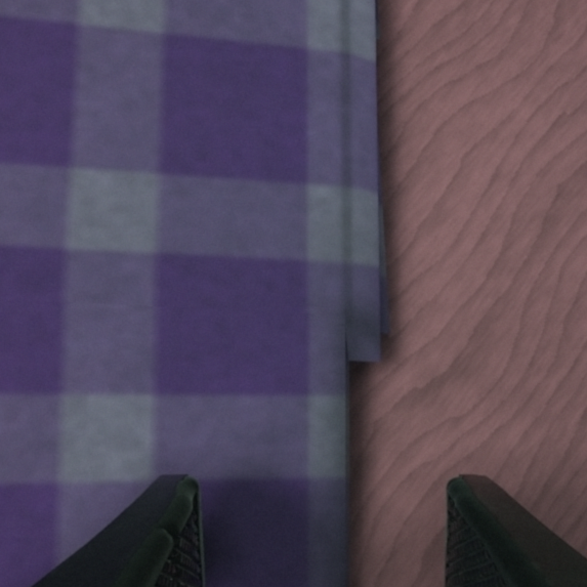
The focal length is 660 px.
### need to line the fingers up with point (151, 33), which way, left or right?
It's left for point (151, 33).

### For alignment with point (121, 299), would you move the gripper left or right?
Left, judging by the image.

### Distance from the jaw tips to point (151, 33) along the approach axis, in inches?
Around 1.7 in to go.

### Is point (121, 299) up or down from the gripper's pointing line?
Shift up.

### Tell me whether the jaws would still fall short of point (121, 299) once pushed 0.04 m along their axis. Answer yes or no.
No

